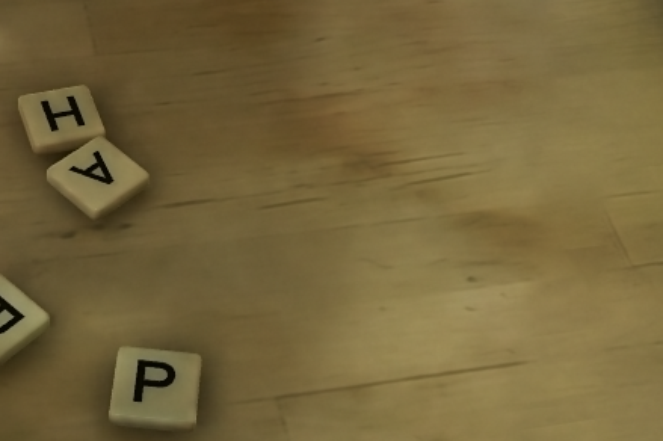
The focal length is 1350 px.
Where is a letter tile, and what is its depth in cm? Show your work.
Pixel: (98, 192)
Opposite edges: (68, 198), (127, 157)
Apparent span = √((127 - 68)² + (198 - 157)²) = 72 px
Physical span ≈ 1.9 cm
Depth = focal length · physical span / apparent span = 1350 · 1.9 / 72 = 35.6 cm
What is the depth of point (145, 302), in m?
0.32
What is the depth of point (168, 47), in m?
0.38
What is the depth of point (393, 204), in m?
0.35
